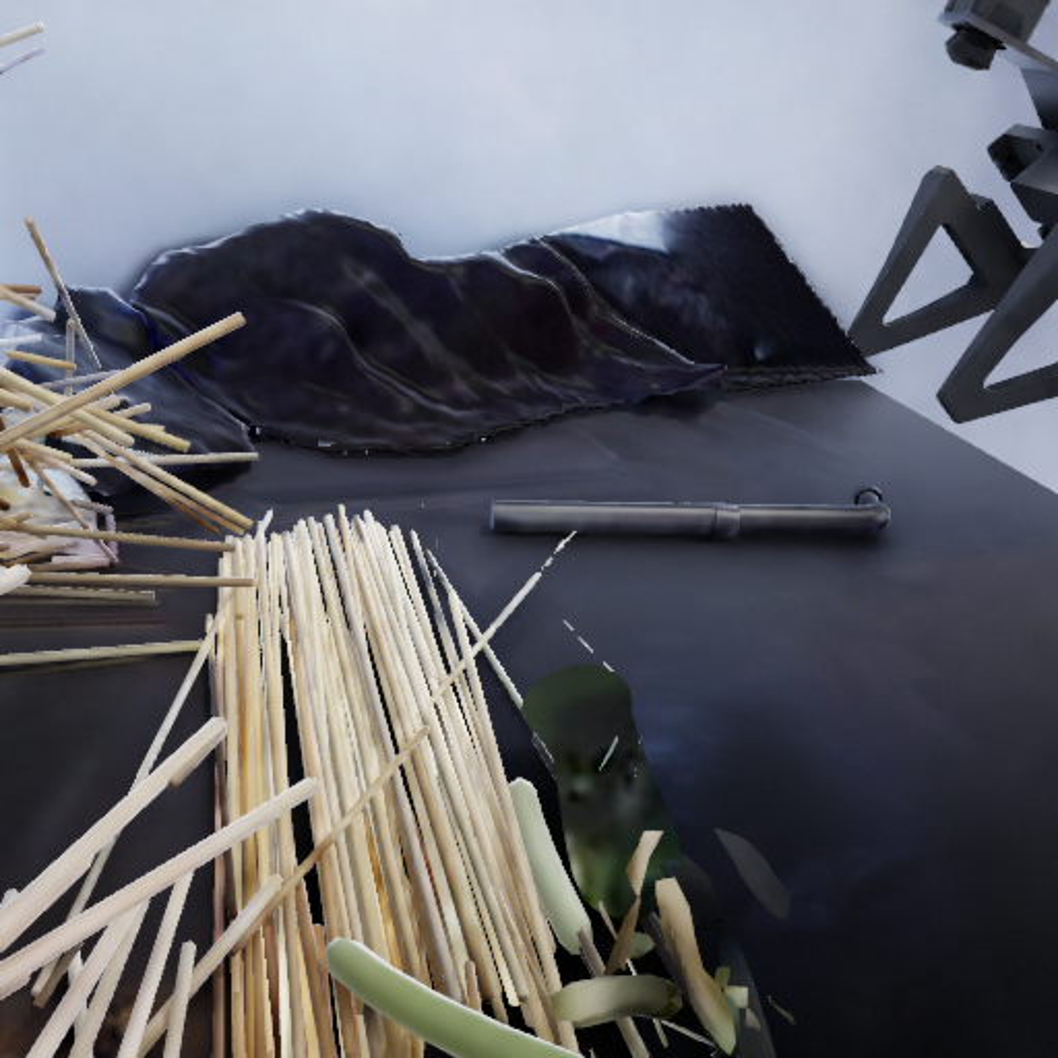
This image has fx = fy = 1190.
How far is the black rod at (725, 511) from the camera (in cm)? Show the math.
Physical span ≈ 16.5 cm
Edges: (492, 515), (888, 509)
Span in the image = √((888 - 492)² + (515 - 509)²) = 396 px
Depth = focal length · physical span / span in the image = 1190 · 16.5 / 396 = 49.6 cm
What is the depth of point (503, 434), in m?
0.589
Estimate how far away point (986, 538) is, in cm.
50.4
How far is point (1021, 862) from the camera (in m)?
0.306
